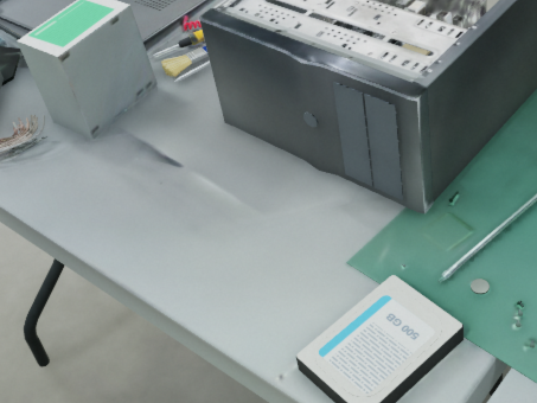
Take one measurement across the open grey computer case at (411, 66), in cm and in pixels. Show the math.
Physical size ≈ 44.8 cm
Opposite edges: (199, 16), (530, 94)
Size in pixels = √((530 - 199)² + (94 - 16)²) = 340 px
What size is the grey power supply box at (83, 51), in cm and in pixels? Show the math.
Physical size ≈ 17.6 cm
Opposite edges: (57, 13), (125, 113)
Size in pixels = √((125 - 57)² + (113 - 13)²) = 121 px
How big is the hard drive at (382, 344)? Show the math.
Physical size ≈ 14.8 cm
Opposite edges: (327, 395), (430, 301)
Size in pixels = √((430 - 327)² + (395 - 301)²) = 139 px
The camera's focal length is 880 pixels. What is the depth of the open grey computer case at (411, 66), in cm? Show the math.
Distance = focal length · physical size / size in pixels = 880 · 44.8 / 340 = 116.0 cm
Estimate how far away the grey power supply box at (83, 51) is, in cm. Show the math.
Distance = focal length · physical size / size in pixels = 880 · 17.6 / 121 = 128.0 cm
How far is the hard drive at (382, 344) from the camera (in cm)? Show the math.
Distance = focal length · physical size / size in pixels = 880 · 14.8 / 139 = 93.7 cm
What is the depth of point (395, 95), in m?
0.962
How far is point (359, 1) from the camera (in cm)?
112.5
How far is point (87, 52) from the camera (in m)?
1.217
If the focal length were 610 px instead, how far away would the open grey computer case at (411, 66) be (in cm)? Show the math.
Distance = focal length · physical size / size in pixels = 610 · 44.8 / 340 = 80.4 cm
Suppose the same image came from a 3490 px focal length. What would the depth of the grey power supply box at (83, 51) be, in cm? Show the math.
Distance = focal length · physical size / size in pixels = 3490 · 17.6 / 121 = 507.6 cm
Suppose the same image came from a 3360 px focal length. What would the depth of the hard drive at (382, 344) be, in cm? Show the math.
Distance = focal length · physical size / size in pixels = 3360 · 14.8 / 139 = 357.8 cm
